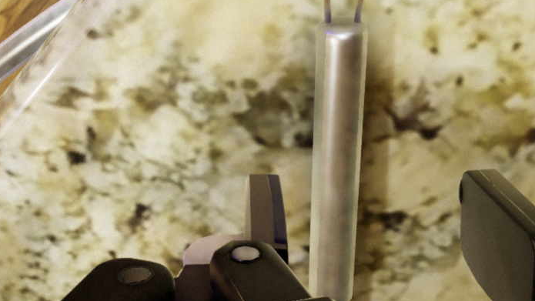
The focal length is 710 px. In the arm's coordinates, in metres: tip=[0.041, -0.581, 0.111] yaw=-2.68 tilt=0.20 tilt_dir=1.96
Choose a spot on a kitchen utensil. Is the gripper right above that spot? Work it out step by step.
Kitchen utensil: at (330, 154)
Going straight down, the gripper lands at: (326, 54)
Offset right in the picture ≈ 0.002 m
Offset up in the picture ≈ -0.039 m
Picture right, in the arm's axes = (cos(yaw), sin(yaw)) = (cos(-2.68), sin(-2.68)) = (-0.895, -0.445)
Picture up, in the arm's axes = (-sin(yaw), cos(yaw)) = (0.445, -0.895)
Move = offset right × picture right + offset up × picture up = 0.002 × (-0.895, -0.445) + (-0.039) × (0.445, -0.895) = (-0.019, 0.034) m
Target = tip + move = (0.041, -0.581) + (-0.019, 0.034) = (0.022, -0.547) m
Distance to move = √((-0.019)² + 0.034²) = 0.039 m
Lined up (within 0.02 m)? 0.039 ≥ 0.02, so no
